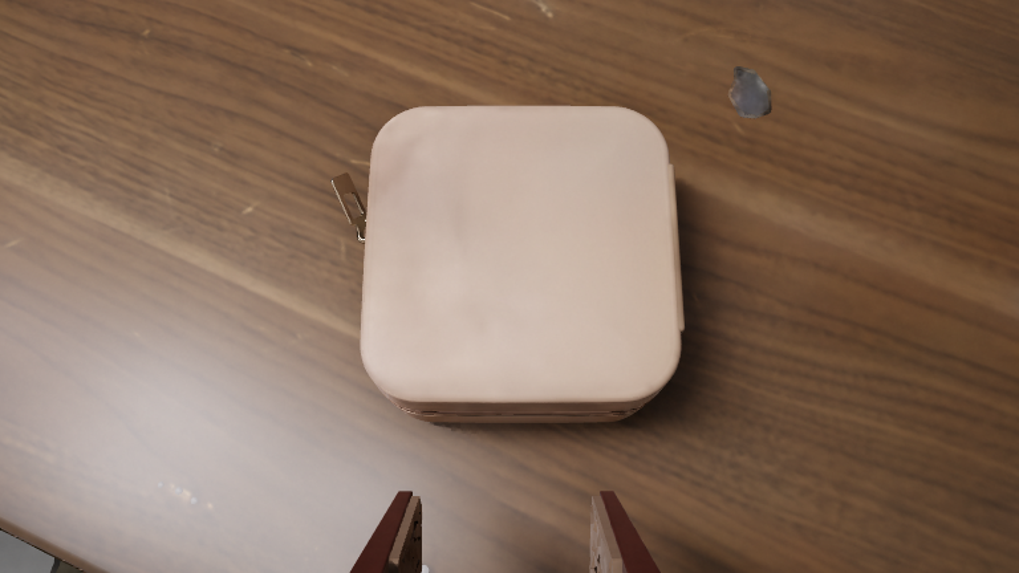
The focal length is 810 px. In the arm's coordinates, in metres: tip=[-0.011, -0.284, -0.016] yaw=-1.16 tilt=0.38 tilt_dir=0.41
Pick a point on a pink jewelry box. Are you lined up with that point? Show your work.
Pink jewelry box: at (486, 284)
Spot straight below the gripper: (507, 539)
Error right in the picture ≈ -0.007 m
Error up in the picture ≈ 0.075 m
Picture right, in the arm's axes = (cos(yaw), sin(yaw)) = (cos(-1.16), sin(-1.16)) = (0.399, -0.917)
Picture up, in the arm's axes = (-sin(yaw), cos(yaw)) = (0.917, 0.399)
Move = error right * picture right + error up * picture up = -0.007 * (0.399, -0.917) + 0.075 * (0.917, 0.399) = (0.066, 0.036) m
Goal = tip + move = (-0.011, -0.284) + (0.066, 0.036) = (0.055, -0.248) m
Length of the move = sqrt(0.066^2 + 0.036^2) = 0.075 m
Lined up (within 0.02 m)? 0.075 >= 0.02, so no
